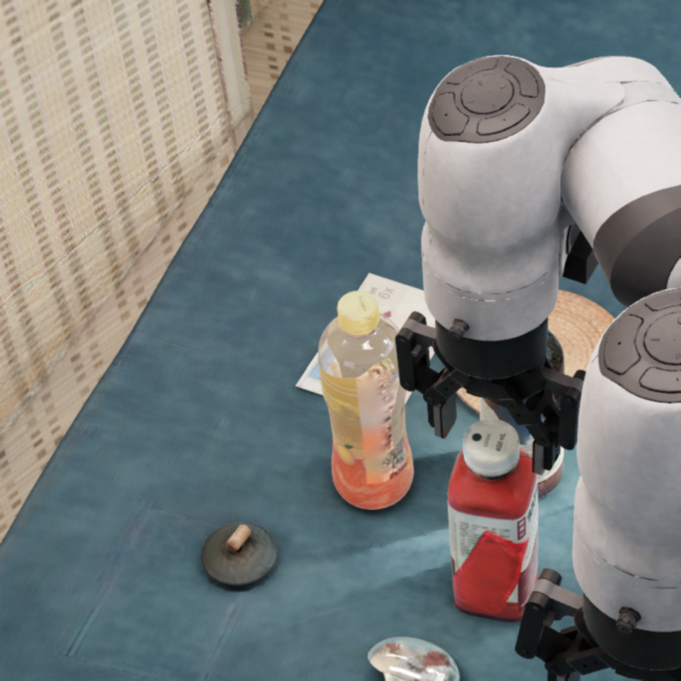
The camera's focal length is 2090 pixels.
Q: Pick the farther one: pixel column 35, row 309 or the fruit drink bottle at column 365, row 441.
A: Pixel column 35, row 309
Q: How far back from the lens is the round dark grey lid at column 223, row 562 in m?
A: 1.64 metres
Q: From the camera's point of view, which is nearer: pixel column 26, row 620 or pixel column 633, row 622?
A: Pixel column 633, row 622
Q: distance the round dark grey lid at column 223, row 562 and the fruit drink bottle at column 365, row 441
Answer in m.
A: 0.15 metres
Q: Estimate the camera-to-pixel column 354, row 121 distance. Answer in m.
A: 1.98 metres
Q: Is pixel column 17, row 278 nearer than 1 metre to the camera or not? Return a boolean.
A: False
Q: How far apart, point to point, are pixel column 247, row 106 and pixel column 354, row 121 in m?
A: 0.12 metres
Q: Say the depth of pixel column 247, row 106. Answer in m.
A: 2.04 metres
